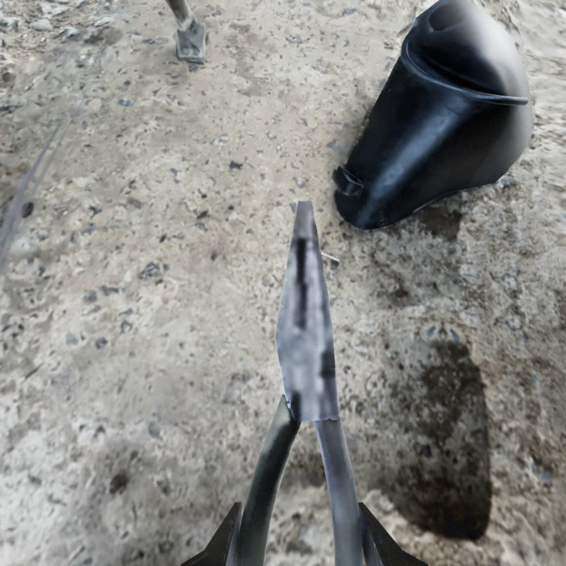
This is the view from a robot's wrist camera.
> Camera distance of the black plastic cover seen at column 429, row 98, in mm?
287
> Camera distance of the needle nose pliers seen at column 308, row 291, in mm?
122
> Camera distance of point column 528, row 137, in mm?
415
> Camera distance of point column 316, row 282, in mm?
122
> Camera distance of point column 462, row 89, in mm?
284
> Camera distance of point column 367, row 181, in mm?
349
